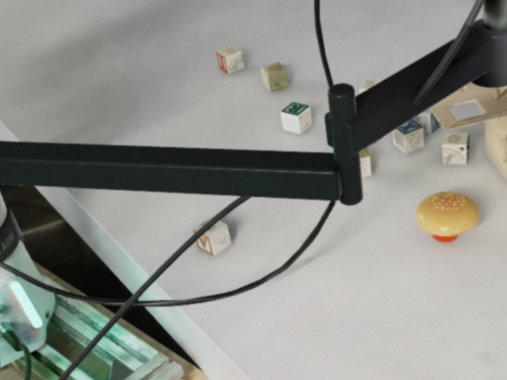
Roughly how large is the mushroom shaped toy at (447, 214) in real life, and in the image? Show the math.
Physical span ≈ 7.0 cm
Edges: (416, 214), (479, 214)
Apparent span = 479 - 416 = 63 px
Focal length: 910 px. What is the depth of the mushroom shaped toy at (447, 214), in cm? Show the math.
Depth = focal length · physical span / apparent span = 910 · 7.0 / 63 = 101.1 cm
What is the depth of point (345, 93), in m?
0.462
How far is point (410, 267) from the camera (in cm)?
101.2
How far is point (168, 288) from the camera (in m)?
1.041
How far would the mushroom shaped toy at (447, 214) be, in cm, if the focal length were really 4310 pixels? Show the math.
Depth = focal length · physical span / apparent span = 4310 · 7.0 / 63 = 478.9 cm
